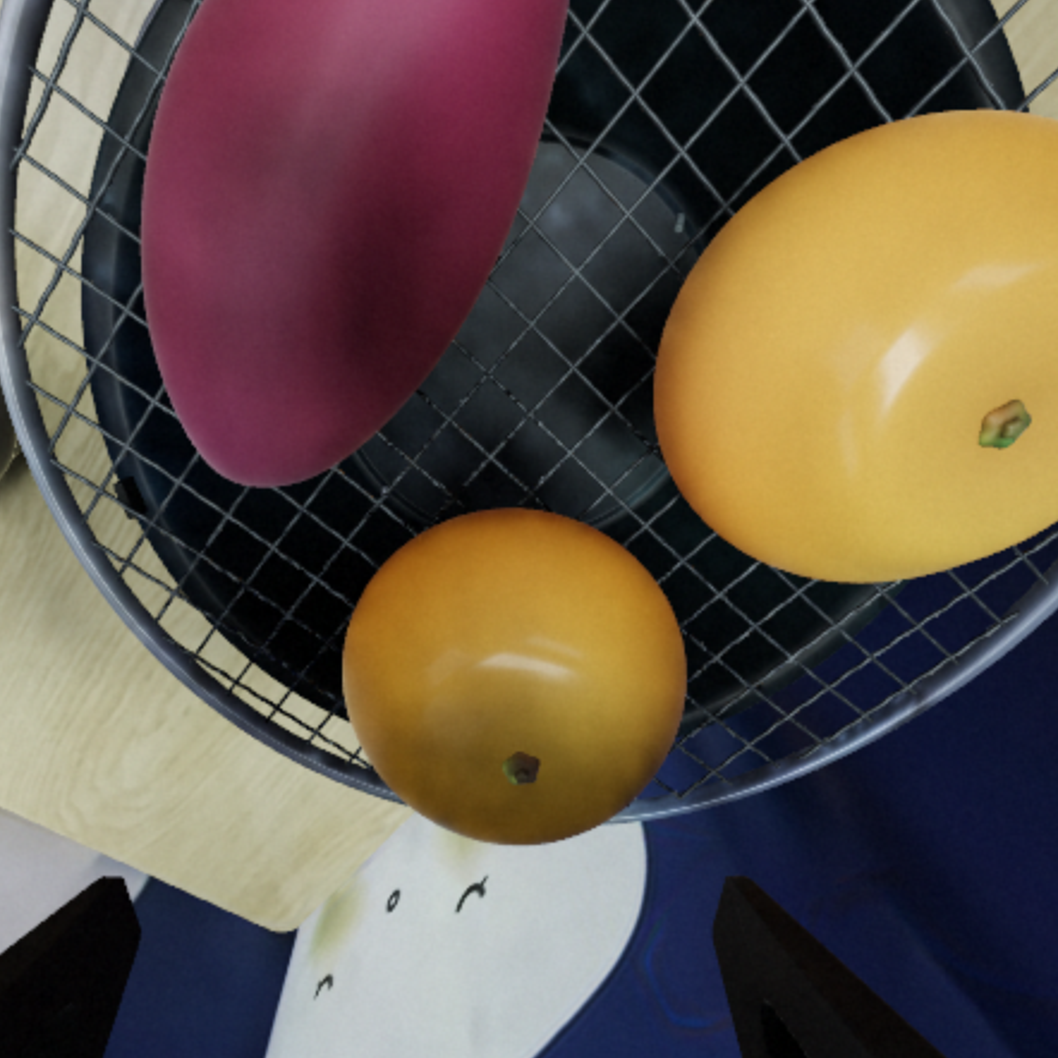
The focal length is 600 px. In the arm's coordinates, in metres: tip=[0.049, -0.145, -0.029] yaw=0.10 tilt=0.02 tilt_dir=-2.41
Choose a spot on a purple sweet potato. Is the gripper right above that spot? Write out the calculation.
Purple sweet potato: pixel (286, 207)
Where the gripper would land: (435, 776)
Offset right in the picture ≈ -0.018 m
Offset up in the picture ≈ 0.095 m
Picture right, in the arm's axes = (cos(yaw), sin(yaw)) = (cos(0.10), sin(0.10)) = (0.995, 0.100)
Picture up, in the arm's axes = (-sin(yaw), cos(yaw)) = (-0.100, 0.995)
Move = offset right × picture right + offset up × picture up = -0.018 × (0.995, 0.100) + 0.095 × (-0.100, 0.995) = (-0.027, 0.093) m
New position = tip + move = (0.049, -0.145) + (-0.027, 0.093) = (0.022, -0.052) m
Length of the move = √((-0.027)² + 0.093²) = 0.097 m
Lined up (within 0.02 m)? 0.097 ≥ 0.02, so no
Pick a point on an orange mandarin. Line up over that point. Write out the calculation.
Orange mandarin: pixel (573, 673)
Where the gripper would land: (435, 776)
Offset right in the picture ≈ 0.025 m
Offset up in the picture ≈ 0.023 m
Picture right, in the arm's axes = (cos(yaw), sin(yaw)) = (cos(0.10), sin(0.10)) = (0.995, 0.100)
Picture up, in the arm's axes = (-sin(yaw), cos(yaw)) = (-0.100, 0.995)
Move = offset right × picture right + offset up × picture up = 0.025 × (0.995, 0.100) + 0.023 × (-0.100, 0.995) = (0.023, 0.025) m
New position = tip + move = (0.049, -0.145) + (0.023, 0.025) = (0.072, -0.120) m
Length of the move = √(0.023² + 0.025²) = 0.034 m
Lined up before moving (within 0.02 m)? 0.034 ≥ 0.02, so no
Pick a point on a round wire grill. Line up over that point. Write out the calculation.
Round wire grill: pixel (5, 149)
Where the gripper would land: (435, 776)
Offset right in the picture ≈ -0.085 m
Offset up in the picture ≈ 0.109 m
Picture right, in the arm's axes = (cos(yaw), sin(yaw)) = (cos(0.10), sin(0.10)) = (0.995, 0.100)
Picture up, in the arm's axes = (-sin(yaw), cos(yaw)) = (-0.100, 0.995)
Move = offset right × picture right + offset up × picture up = -0.085 × (0.995, 0.100) + 0.109 × (-0.100, 0.995) = (-0.095, 0.100) m
New position = tip + move = (0.049, -0.145) + (-0.095, 0.100) = (-0.046, -0.045) m
Length of the move = √((-0.095)² + 0.100²) = 0.138 m
Lined up before moving (within 0.02 m)? 0.138 ≥ 0.02, so no
